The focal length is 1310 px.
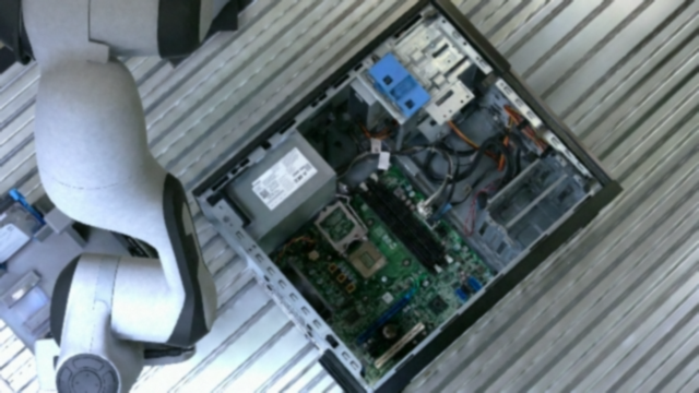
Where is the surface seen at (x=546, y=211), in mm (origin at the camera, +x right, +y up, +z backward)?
(275, -21, -1834)

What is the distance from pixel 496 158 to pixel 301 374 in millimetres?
400

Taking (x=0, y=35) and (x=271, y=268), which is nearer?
(x=0, y=35)

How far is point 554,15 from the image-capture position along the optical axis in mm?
1910

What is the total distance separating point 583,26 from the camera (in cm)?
190.7

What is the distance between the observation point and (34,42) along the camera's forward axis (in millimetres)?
1235

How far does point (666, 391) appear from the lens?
1.787 m

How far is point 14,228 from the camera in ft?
5.658

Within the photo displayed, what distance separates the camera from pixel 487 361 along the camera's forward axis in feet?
5.882

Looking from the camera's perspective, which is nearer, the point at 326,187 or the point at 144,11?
the point at 144,11

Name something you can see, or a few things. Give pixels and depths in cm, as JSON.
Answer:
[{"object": "black open computer case", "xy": [362, 270], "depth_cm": 179.7}]

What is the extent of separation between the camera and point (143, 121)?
1282mm

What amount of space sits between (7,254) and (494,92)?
69.5 cm

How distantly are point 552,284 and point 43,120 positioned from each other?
84.3cm

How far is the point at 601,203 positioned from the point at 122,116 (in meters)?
0.687

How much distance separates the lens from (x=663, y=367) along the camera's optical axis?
5.884 feet

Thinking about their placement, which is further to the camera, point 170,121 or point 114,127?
point 170,121

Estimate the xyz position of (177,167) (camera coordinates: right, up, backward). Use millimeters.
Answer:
(-241, 41, -1842)
